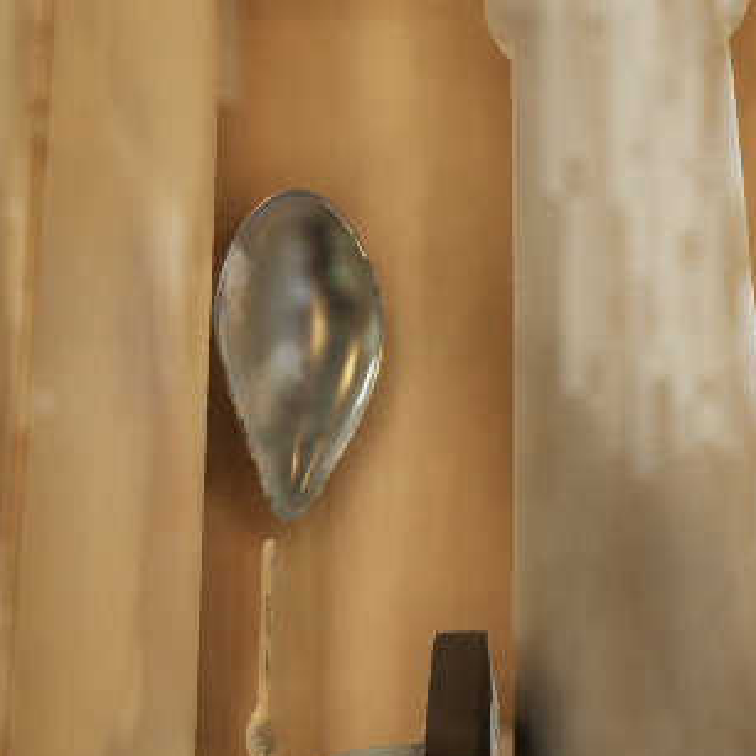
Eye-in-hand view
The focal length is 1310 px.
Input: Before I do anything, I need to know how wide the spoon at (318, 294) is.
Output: Probably around 27 mm.
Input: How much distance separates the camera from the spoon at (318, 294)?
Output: The depth is 207 mm.
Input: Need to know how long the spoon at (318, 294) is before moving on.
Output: 43 mm, roughly.
